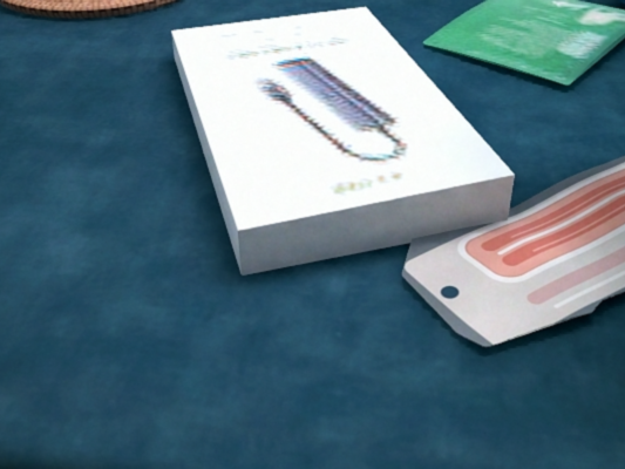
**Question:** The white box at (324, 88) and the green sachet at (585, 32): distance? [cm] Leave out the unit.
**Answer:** 16.7

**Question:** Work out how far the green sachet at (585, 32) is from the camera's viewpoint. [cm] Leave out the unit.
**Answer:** 46.6

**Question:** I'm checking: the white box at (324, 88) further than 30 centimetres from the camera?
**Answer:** yes

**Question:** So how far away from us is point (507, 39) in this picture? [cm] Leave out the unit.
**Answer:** 46.6

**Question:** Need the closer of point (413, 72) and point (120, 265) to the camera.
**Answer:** point (120, 265)

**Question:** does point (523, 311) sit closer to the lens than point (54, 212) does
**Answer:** yes

